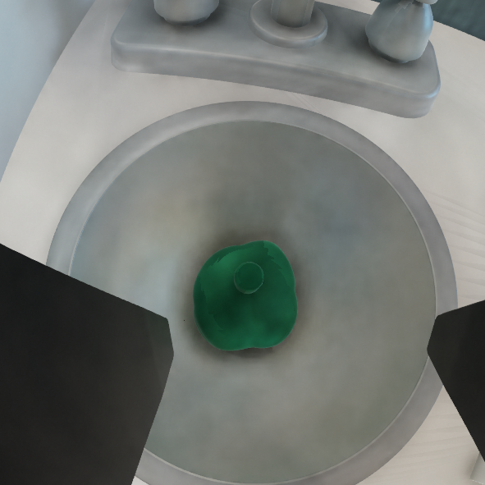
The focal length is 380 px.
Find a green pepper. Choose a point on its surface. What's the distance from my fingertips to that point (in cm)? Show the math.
Where the fingertips would meet: at (305, 336), depth ≈ 8.8 cm
Green pepper: at (236, 281), depth ≈ 15.0 cm
Ahead = object depth - fingertip depth = 15.0 - 8.8 = 6.2 cm
Right of the fingertips ≈ -2.1 cm
Down from the fingertips ≈ -0.9 cm
Total distance = √(ahead² + right² + down²) = √(6.2² + (-2.1)² + (-0.9)²) = 6.6 cm
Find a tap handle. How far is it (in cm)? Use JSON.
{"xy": [404, 12], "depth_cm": 12.7}
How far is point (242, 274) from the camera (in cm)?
14.9
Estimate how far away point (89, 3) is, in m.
0.16
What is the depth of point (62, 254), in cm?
12.6
